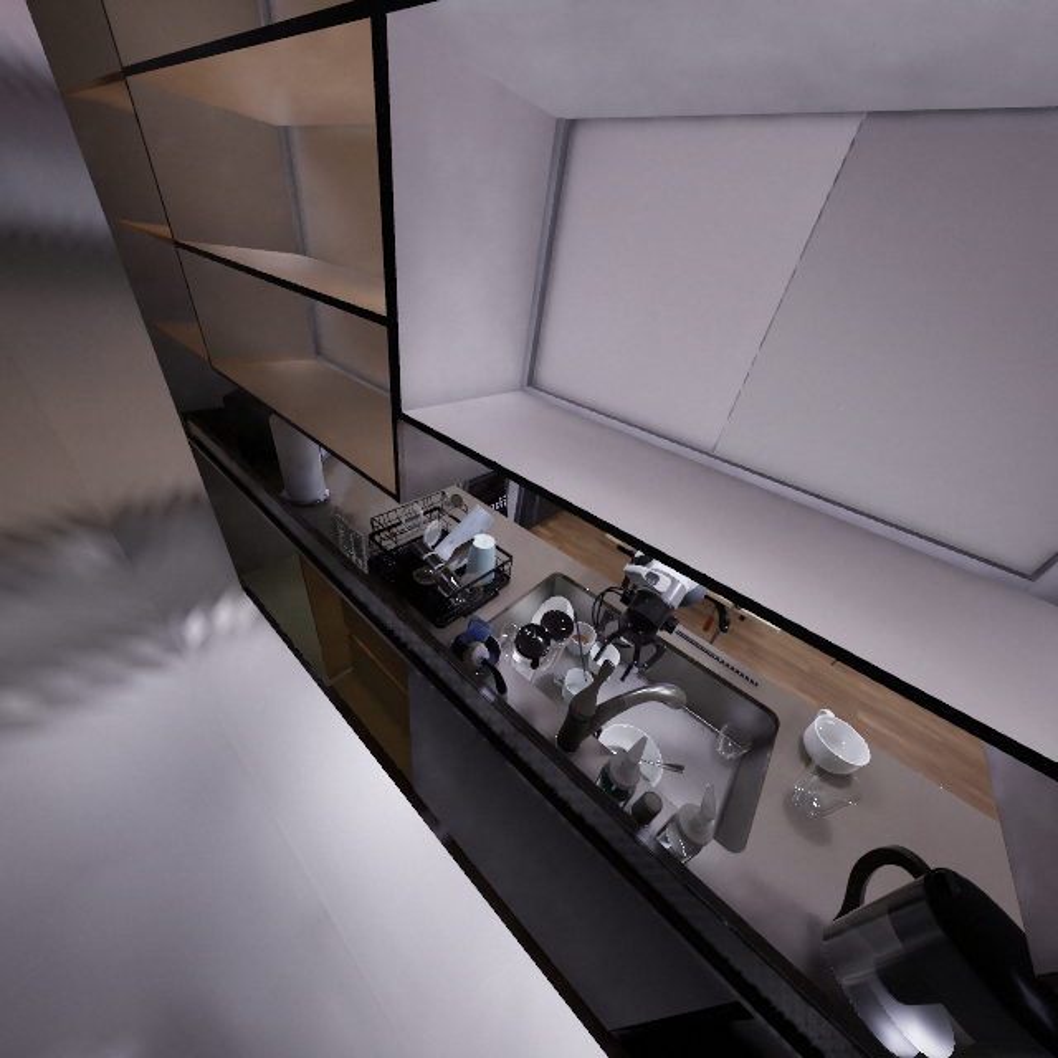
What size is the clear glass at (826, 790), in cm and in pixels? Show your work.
True size ≈ 13.2 cm
Endpoints: (803, 814), (849, 768)
Size in pixels = √((849 - 803)² + (814 - 768)²) = 65 px
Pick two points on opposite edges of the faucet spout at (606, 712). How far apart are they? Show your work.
True size ≈ 25.5 cm
Endpoints: (558, 732), (674, 685)
Size in pixels = √((674 - 558)² + (732 - 685)²) = 125 px
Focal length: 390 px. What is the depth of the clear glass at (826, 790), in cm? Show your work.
Depth = focal length × true size / size in pixels = 390 × 13.2 / 65 = 79.2 cm
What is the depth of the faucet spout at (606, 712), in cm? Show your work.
Depth = focal length × true size / size in pixels = 390 × 25.5 / 125 = 79.6 cm
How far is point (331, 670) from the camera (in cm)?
168.1
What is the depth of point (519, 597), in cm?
118.3
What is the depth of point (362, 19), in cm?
40.9
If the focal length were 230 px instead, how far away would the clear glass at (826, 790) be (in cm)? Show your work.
Depth = focal length × true size / size in pixels = 230 × 13.2 / 65 = 46.7 cm
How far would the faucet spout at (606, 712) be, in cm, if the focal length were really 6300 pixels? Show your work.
Depth = focal length × true size / size in pixels = 6300 × 25.5 / 125 = 1285.2 cm
